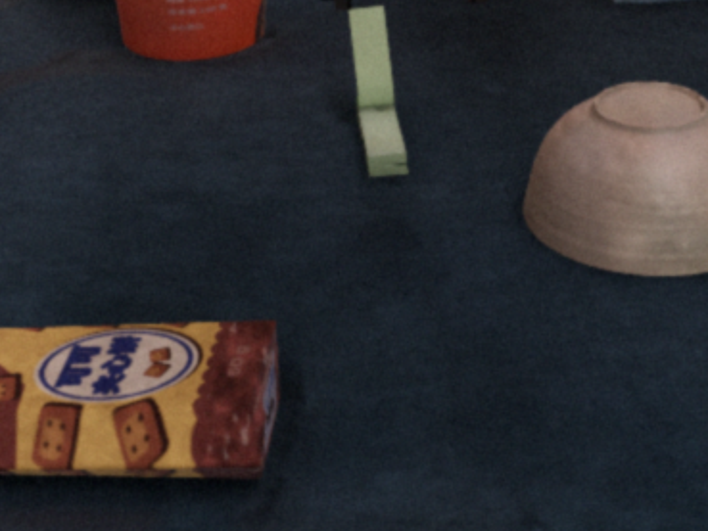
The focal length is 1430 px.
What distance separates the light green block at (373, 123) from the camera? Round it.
about 0.75 meters
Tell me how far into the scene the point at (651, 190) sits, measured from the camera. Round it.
about 0.62 meters
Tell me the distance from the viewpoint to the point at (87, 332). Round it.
about 0.55 meters
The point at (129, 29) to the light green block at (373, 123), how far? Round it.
about 0.20 meters
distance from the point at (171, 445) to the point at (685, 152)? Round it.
about 0.27 meters
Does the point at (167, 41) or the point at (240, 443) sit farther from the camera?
the point at (167, 41)
